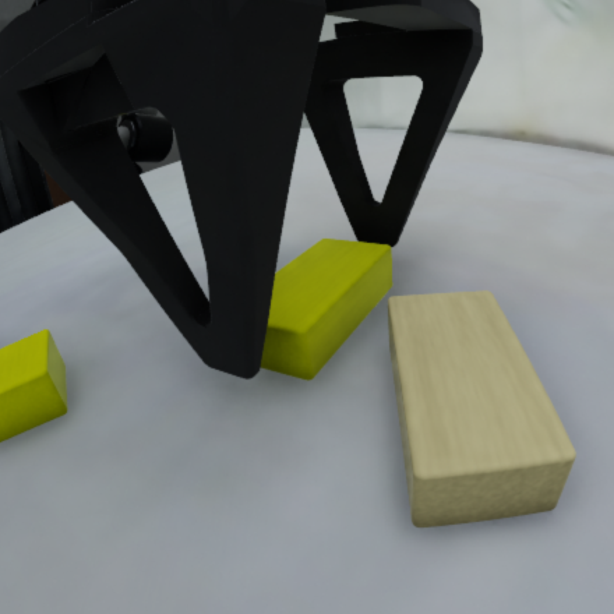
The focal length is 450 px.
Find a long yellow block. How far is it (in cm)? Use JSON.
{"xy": [356, 276], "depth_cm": 12.4}
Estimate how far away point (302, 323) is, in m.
0.10
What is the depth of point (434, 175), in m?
0.28
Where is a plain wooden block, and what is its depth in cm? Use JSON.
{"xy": [496, 466], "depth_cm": 6.5}
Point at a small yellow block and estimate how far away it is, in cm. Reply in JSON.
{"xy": [3, 388], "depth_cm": 9.1}
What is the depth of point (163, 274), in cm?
8.4
